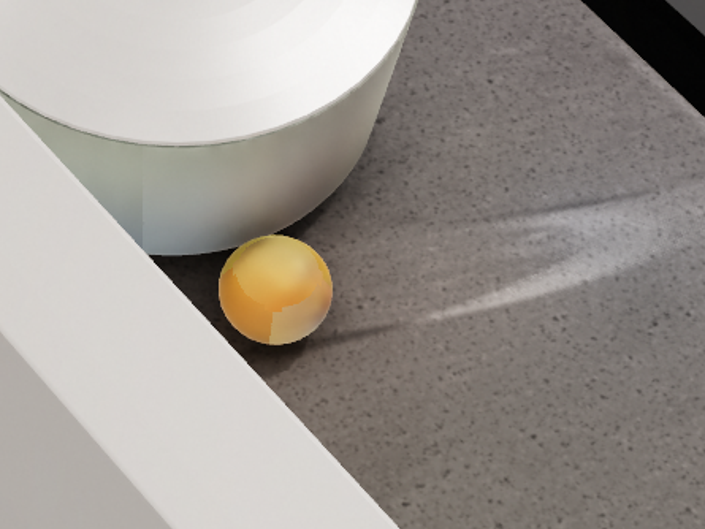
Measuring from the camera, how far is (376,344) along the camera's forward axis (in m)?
1.331

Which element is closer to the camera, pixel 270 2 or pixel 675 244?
pixel 270 2

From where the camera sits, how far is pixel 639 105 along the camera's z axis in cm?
143.2

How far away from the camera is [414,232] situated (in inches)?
54.02

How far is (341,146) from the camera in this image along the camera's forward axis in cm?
130.4

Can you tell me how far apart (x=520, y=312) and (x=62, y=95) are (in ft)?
0.933

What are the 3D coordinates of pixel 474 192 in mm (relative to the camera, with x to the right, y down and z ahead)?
(67, -40, 1390)

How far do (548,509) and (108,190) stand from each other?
0.278 metres

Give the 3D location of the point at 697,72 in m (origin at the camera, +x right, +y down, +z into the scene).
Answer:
(0.307, -0.171, 2.238)

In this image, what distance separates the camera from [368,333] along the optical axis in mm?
1334

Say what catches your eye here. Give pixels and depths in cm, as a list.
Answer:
- orange (274, 308): 128.9 cm

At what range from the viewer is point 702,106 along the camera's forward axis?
2261 millimetres

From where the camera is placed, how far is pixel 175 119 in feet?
4.019

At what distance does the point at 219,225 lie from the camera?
130.5 centimetres

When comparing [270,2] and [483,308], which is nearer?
[270,2]

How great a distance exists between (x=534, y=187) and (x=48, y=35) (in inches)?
11.99

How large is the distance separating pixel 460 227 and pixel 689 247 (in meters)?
0.127

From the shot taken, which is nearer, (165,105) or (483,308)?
(165,105)
